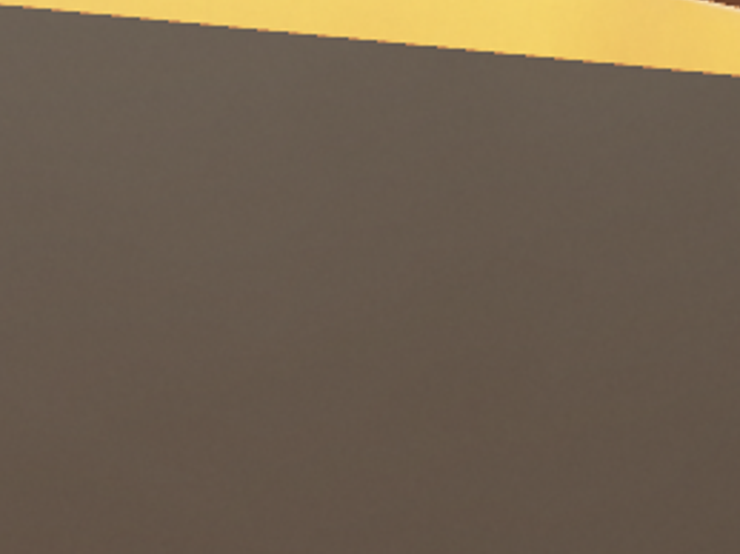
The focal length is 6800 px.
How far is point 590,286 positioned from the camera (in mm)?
829

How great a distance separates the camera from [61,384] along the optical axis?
816 mm

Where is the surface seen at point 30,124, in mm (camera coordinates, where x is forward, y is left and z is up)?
(870, 44, 20)

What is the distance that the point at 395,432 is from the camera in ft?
2.63

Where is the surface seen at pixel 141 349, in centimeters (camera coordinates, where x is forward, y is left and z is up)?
(82.2, 2.8, -0.9)

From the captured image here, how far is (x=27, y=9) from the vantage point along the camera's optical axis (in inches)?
35.27

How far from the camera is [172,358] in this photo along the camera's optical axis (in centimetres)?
82.0

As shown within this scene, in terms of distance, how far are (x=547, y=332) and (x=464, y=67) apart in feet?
0.22

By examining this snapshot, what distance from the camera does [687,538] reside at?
780mm

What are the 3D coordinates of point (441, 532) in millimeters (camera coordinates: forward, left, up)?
(784, -8, -30)

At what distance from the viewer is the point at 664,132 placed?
0.86m

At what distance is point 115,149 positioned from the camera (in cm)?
86.3

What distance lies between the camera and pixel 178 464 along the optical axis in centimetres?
80.0
